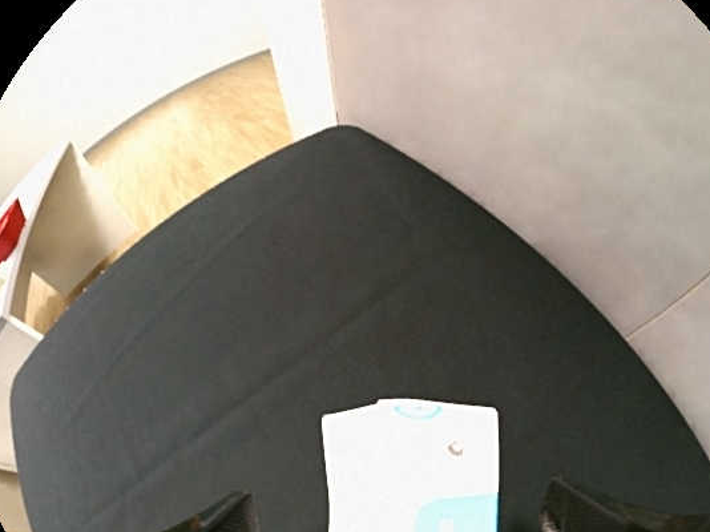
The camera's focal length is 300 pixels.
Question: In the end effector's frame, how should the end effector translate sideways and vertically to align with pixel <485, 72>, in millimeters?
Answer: Go 65 millimeters right and 230 millimeters up.

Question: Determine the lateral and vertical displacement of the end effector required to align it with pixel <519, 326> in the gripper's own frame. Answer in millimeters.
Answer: It's 87 millimeters right and 52 millimeters up.

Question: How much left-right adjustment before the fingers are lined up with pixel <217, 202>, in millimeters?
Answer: Estimate: 173 millimeters left.

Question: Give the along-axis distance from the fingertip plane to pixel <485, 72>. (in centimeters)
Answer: Pixel <485, 72> is 8.1 centimeters ahead.

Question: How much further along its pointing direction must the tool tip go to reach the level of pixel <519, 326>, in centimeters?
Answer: That'd be 11.1 centimeters.

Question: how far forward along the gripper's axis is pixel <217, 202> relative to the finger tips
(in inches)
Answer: 7.3 inches along the approach axis.

